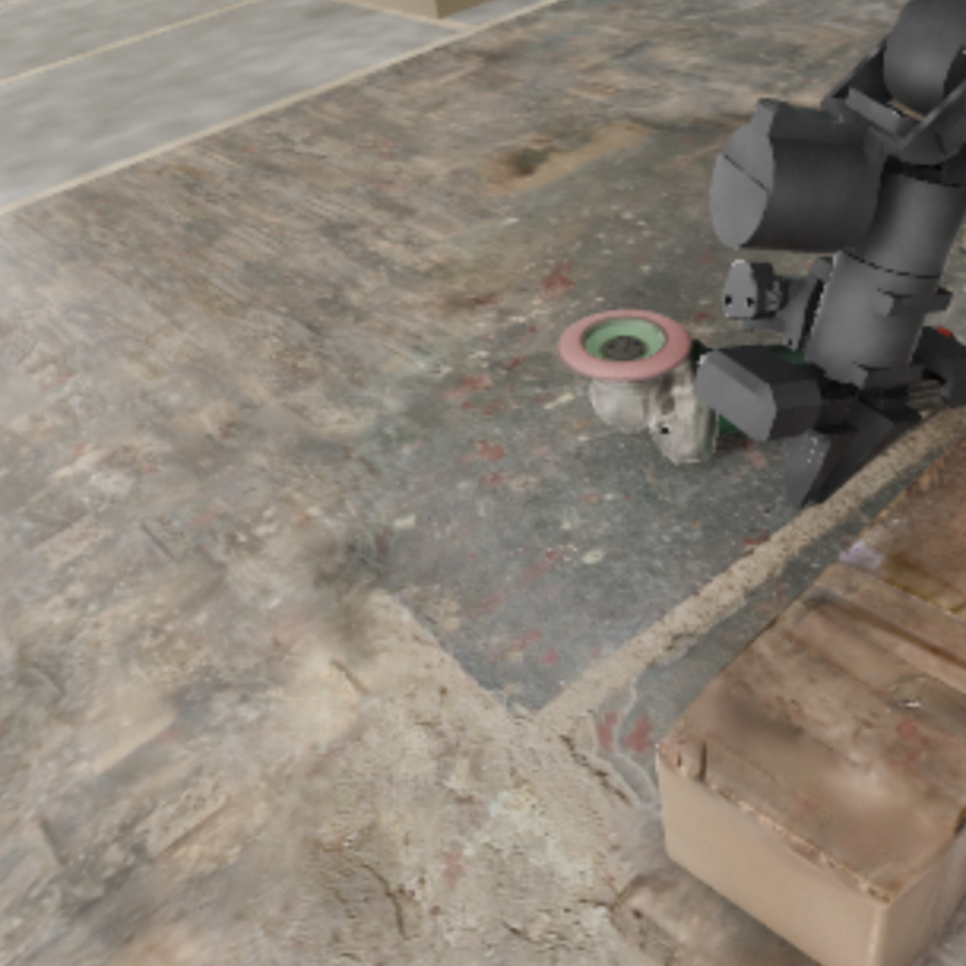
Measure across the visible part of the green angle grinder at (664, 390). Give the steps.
Real span ~ 14.1 cm
Edge pixels: (590, 316), (715, 441)
Apparent span = sqrt((715 - 590)**2 + (441 - 316)**2) = 177 px
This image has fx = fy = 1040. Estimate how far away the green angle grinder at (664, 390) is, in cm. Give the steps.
Distance from the camera = focal length * real span / apparent span = 1040 * 14.1 / 177 = 82.8 cm
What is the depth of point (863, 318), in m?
0.543
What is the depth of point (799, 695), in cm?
54.5
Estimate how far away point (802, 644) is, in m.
0.571
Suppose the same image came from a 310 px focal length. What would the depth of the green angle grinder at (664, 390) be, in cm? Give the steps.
Distance from the camera = focal length * real span / apparent span = 310 * 14.1 / 177 = 24.7 cm
